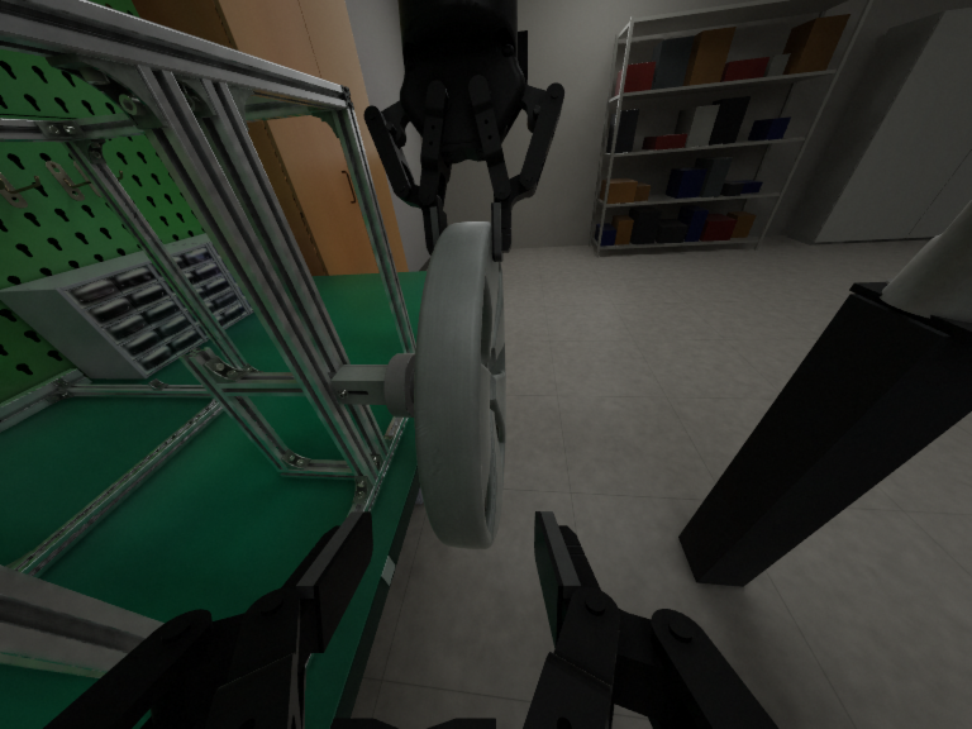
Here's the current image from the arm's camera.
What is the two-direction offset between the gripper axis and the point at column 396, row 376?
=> left: 7.2cm; up: 3.8cm
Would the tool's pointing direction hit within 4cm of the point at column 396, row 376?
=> no
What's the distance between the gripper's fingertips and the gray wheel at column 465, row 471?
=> 3.8cm
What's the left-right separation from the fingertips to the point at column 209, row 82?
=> left: 16.3cm
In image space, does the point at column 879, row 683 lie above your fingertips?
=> no
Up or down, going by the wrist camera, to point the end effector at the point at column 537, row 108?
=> up
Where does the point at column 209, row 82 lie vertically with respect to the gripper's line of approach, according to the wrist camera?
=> up: 23.9cm
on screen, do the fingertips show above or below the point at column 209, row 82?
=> below
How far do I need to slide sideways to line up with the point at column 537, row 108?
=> right: 4.6cm
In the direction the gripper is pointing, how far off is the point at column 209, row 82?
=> 9.4cm
